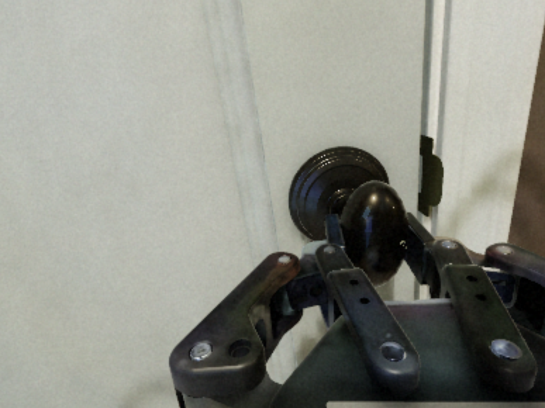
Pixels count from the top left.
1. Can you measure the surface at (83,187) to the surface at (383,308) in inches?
7.3 inches
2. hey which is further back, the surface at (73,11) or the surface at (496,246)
the surface at (73,11)
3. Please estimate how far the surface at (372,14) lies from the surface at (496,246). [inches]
5.2 inches
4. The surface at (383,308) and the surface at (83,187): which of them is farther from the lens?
the surface at (83,187)
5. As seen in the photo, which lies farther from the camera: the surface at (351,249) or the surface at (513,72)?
the surface at (513,72)
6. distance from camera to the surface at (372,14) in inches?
6.2 inches
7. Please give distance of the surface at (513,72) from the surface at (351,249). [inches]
5.9 inches
